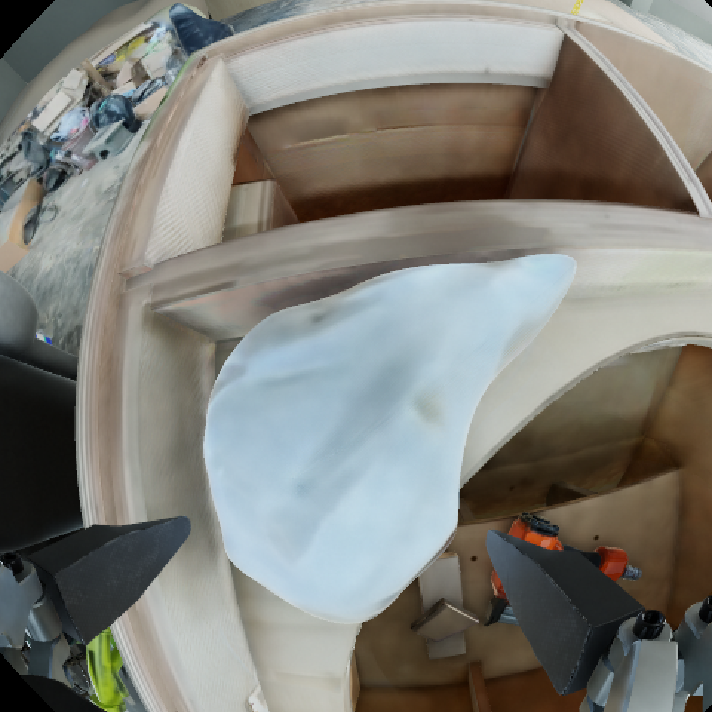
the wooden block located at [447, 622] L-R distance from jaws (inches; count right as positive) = 4
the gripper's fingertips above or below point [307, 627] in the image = above
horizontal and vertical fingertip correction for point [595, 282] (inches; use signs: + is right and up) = 5, 4
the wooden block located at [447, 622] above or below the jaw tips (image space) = below
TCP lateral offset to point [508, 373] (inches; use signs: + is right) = 3
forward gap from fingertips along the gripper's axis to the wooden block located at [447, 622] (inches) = 10
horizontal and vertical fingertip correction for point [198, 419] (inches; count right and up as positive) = -3, 1
